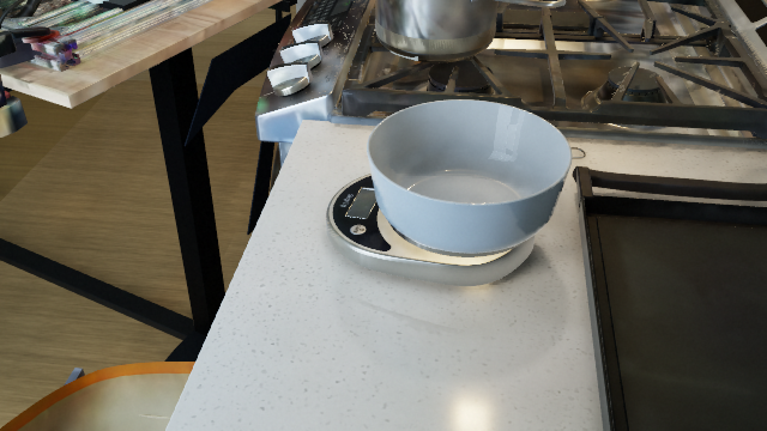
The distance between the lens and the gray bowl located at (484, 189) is 68.6 cm.
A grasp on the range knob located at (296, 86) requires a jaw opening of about 5.6 cm.
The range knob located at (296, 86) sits 90.1 cm from the camera.
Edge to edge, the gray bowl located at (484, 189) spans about 16.0 cm.
